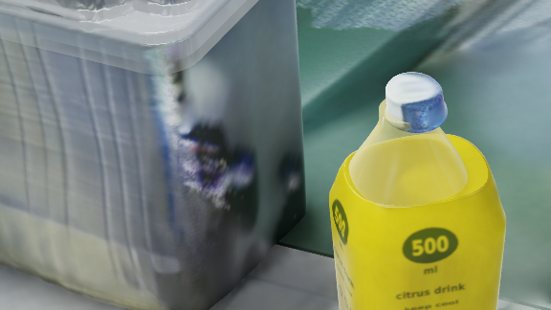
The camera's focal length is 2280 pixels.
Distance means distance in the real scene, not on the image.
**What distance is there between pixel (230, 214) and pixel (116, 162)?**
The distance is about 0.09 m.

**Not the pixel distance, the real one: how far is pixel (129, 299) from the clear plastic lid at (242, 8)?**
Just about 0.22 m.

**What's the camera's distance to the clear plastic lid at (242, 8)?**
1.40 m from the camera.

**In this photo, does pixel (23, 206) lie less than 4 m from the point the shot was taken from? (Y/N)**
Y

**Say the depth of pixel (16, 77).**
Looks like 1.42 m.

